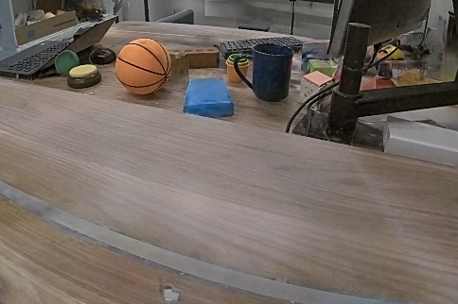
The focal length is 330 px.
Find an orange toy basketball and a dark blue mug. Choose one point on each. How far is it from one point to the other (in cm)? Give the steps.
Orange toy basketball: at (147, 65), depth ≈ 62.8 cm
Dark blue mug: at (273, 66), depth ≈ 61.9 cm
Difference in the image plane ≈ 24.2 cm
Depth difference = 62.8 − 61.9 = 0.9 cm
Total distance = √(difference in the image plane² + depth difference²) = √(24.2² + 0.9²) = 24.2 cm
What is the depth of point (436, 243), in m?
0.28
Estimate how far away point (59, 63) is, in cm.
77.7
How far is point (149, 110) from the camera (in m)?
0.54
